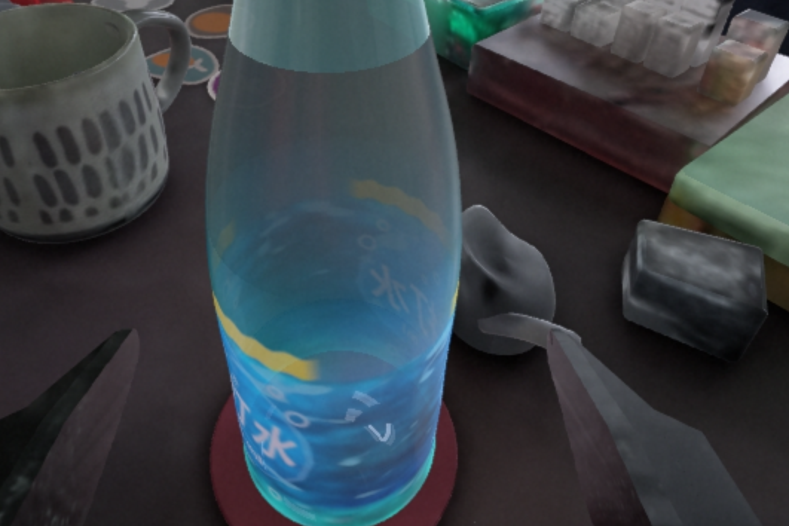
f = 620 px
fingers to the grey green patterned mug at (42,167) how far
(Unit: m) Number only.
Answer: 0.201
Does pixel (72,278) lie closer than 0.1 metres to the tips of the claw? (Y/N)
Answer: N.
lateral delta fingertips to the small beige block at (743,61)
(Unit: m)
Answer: 0.211 to the right
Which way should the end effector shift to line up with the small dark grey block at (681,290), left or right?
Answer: right
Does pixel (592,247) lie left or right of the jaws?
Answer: right
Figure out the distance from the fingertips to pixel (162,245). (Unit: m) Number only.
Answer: 0.201
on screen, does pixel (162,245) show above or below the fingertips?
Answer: Above.
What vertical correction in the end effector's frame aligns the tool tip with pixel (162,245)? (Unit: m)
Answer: 0.073 down
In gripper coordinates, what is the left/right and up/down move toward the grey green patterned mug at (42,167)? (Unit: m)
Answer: 0.137 to the left; 0.023 down
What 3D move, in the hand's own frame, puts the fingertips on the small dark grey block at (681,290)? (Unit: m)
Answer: 0.137 to the right; 0.059 down; 0.100 forward
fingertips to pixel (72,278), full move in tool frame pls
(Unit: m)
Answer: 0.132 to the left; 0.079 down; 0.141 forward
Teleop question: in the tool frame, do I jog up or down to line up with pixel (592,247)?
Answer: down
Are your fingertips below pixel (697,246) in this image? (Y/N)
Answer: Y.
